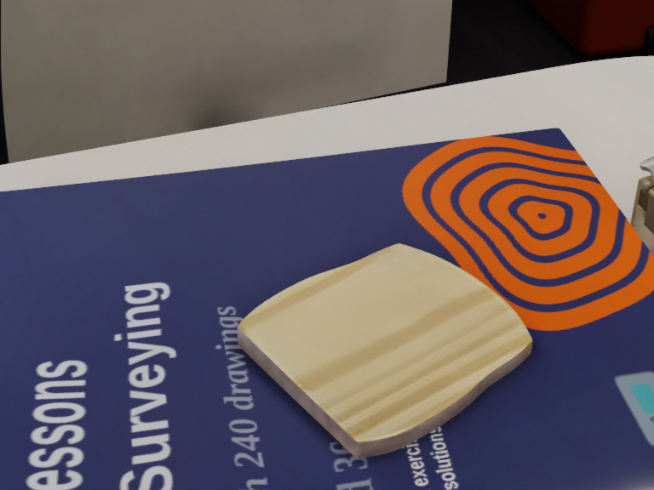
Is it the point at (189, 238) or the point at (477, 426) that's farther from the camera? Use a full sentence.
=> Checking the point at (189, 238) against the point at (477, 426), the farther from the camera turns out to be the point at (189, 238).
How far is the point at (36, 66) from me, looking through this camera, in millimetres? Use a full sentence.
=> Measured from the camera, the point at (36, 66) is 1837 mm away.
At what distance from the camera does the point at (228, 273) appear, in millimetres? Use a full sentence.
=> Looking through the camera, the point at (228, 273) is about 374 mm away.
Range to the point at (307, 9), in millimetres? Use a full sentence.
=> Judging by eye, the point at (307, 9) is 1973 mm from the camera.
